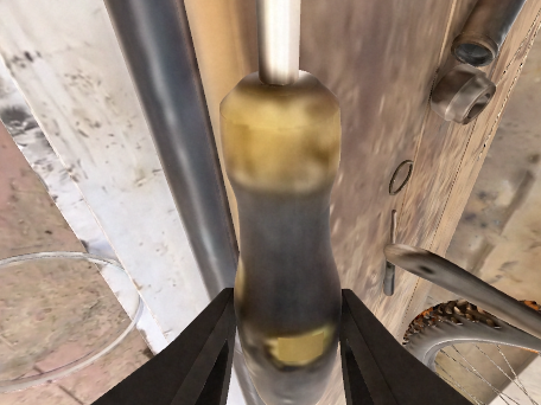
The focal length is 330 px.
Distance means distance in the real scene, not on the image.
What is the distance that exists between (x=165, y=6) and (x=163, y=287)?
62.9 centimetres

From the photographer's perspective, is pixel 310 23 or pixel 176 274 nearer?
pixel 310 23

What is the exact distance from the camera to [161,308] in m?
0.682

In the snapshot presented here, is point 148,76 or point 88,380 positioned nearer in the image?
point 148,76

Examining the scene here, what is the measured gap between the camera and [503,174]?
22.17 inches

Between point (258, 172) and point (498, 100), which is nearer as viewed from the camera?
point (258, 172)

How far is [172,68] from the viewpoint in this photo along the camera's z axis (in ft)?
0.355

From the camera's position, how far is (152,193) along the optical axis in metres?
0.544

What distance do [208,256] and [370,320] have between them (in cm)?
12.3

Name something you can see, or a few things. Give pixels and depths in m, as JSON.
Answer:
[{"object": "screwdriver", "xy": [281, 309], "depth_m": 0.082}]

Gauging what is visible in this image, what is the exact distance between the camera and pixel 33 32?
0.353 meters

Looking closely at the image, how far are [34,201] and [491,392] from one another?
53.99 inches

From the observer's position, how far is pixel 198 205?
6.17 inches

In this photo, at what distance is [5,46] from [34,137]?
0.506 metres

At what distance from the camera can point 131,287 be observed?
1.172 m

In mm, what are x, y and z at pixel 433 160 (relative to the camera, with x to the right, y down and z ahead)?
(136, -35, 267)

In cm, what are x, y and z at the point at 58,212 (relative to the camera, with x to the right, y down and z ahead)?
(-62.5, 2.9, 103.0)

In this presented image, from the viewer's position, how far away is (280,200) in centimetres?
6.2
